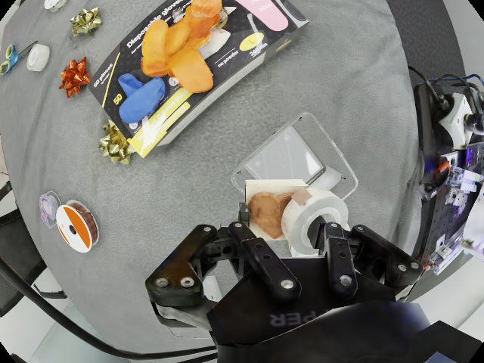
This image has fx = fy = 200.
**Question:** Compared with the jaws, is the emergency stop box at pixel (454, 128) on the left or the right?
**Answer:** right

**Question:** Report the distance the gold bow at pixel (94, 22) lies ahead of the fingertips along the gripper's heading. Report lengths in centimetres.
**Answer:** 9.7 centimetres

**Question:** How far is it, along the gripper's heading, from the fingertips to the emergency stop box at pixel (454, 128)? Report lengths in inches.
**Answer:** 2.0 inches

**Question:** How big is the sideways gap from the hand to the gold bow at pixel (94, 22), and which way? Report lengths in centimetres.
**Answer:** left by 26.3 centimetres

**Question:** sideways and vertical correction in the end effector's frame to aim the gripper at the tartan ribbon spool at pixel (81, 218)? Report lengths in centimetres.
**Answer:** left by 30.3 centimetres / down by 6.2 centimetres

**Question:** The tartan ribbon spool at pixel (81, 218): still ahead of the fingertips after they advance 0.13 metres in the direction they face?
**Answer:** no

